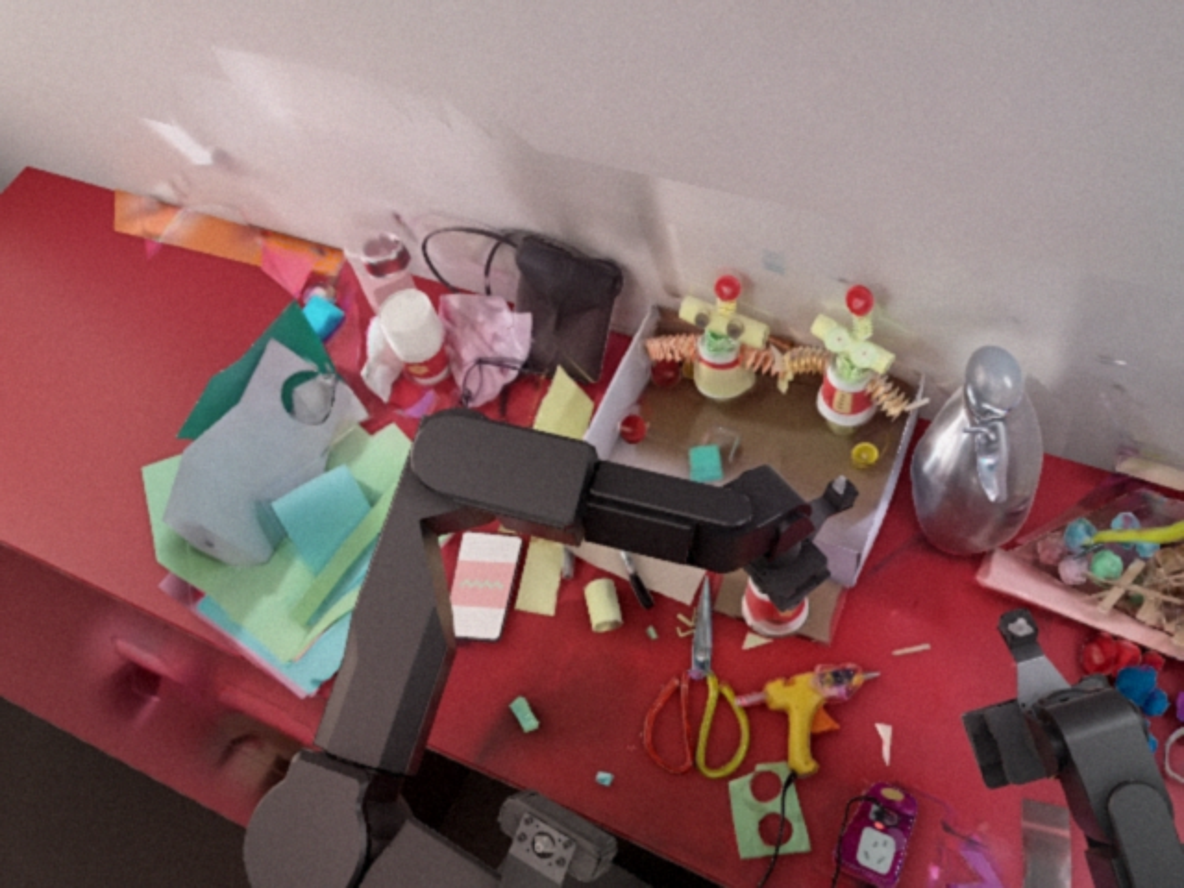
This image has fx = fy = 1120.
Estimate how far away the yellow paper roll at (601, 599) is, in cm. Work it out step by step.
True span ≈ 6.4 cm
Edge pixels: (597, 579), (608, 630)
Apparent span = √((608 − 597)² + (630 − 579)²) = 52 px
Distance from the camera = focal length × true span ÷ apparent span = 1120 × 6.4 ÷ 52 = 137.8 cm
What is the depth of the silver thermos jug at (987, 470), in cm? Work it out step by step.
True span ≈ 14.8 cm
Edge pixels: (910, 466), (1039, 473)
Apparent span = √((1039 − 910)² + (473 − 466)²) = 129 px
Distance from the camera = focal length × true span ÷ apparent span = 1120 × 14.8 ÷ 129 = 128.5 cm
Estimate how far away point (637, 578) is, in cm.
135.2
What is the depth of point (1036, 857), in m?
1.123
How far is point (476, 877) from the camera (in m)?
0.915
